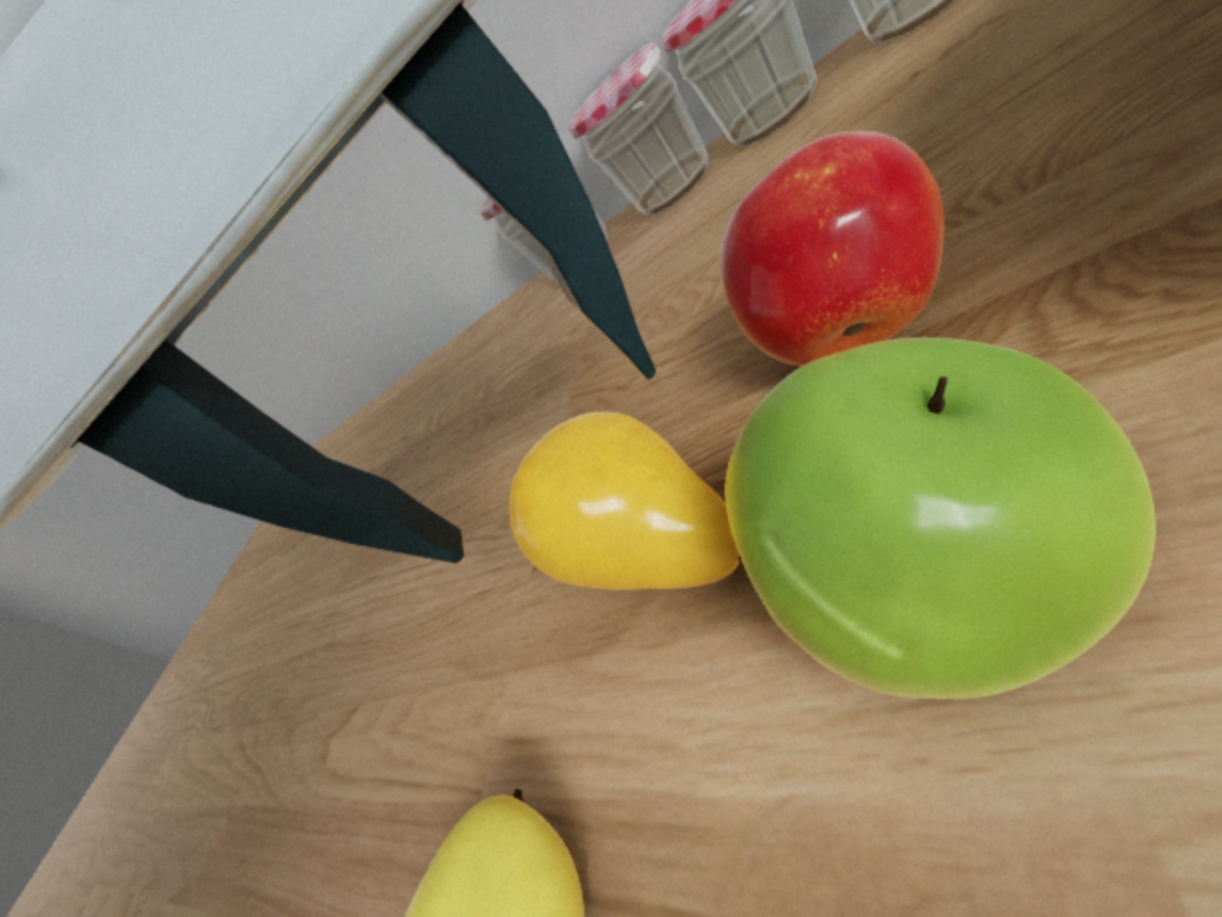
To grasp the glass jar at (x=640, y=130), what opening width is needed, in m? Roughly is fine. Digits only.
Answer: 0.08
For this image, determine the depth of the red apple at (x=851, y=219). (in m) Roughly is fine. Digits only.
Answer: 0.16
